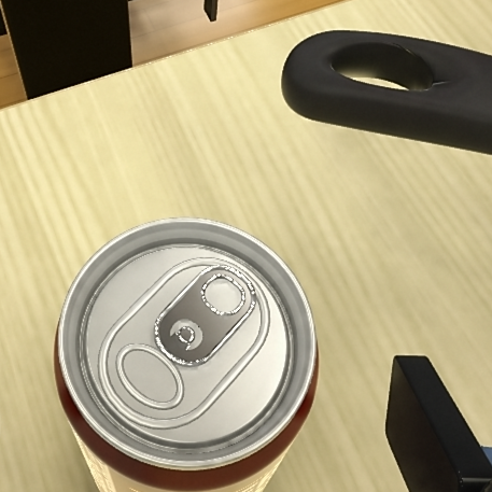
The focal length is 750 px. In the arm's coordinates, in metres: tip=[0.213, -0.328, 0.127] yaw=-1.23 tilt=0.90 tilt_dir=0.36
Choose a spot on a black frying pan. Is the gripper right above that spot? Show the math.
Black frying pan: at (455, 75)
Going straight down, the gripper lands at: (181, 429)
Error right in the picture ≈ 0.078 m
Error up in the picture ≈ 0.079 m
Picture right, in the arm's axes = (cos(yaw), sin(yaw)) = (cos(-1.23), sin(-1.23)) = (0.334, -0.942)
Picture up, in the arm's axes = (-sin(yaw), cos(yaw)) = (0.942, 0.334)
Move = error right × picture right + error up × picture up = 0.078 × (0.334, -0.942) + 0.079 × (0.942, 0.334) = (0.100, -0.047) m
Target = tip + move = (0.213, -0.328) + (0.100, -0.047) = (0.313, -0.375) m
Length of the move = √(0.100² + (-0.047)²) = 0.110 m
Lined up (within 0.02 m)? 0.110 ≥ 0.02, so no
